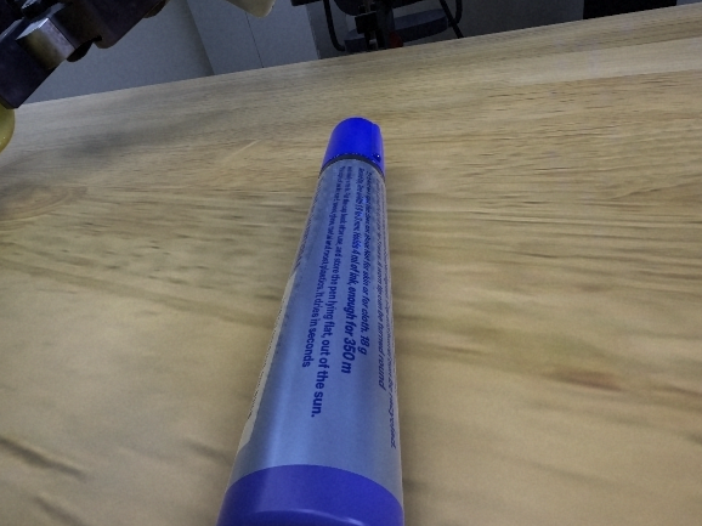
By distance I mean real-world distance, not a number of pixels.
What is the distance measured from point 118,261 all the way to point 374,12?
1.223ft

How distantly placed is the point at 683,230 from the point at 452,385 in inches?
2.32

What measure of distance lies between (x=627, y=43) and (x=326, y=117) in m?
0.147

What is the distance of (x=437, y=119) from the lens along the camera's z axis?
0.176 m

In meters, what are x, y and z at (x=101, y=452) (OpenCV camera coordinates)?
(-0.041, 0.031, 0.072)

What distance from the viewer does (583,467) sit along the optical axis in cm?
5.4

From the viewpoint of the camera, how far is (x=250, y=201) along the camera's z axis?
0.148 m

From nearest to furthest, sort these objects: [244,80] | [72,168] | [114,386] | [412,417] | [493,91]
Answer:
[412,417] < [114,386] < [493,91] < [72,168] < [244,80]

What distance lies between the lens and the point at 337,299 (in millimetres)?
61

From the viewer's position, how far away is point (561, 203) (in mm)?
105

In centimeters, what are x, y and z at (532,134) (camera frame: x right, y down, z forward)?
(5.9, -4.2, 14.3)

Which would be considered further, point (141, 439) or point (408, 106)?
point (408, 106)

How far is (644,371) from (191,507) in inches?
2.61

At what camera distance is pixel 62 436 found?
7.7 cm

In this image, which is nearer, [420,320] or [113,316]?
[420,320]

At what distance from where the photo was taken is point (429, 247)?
0.333 feet

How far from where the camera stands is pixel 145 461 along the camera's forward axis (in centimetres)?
6.9
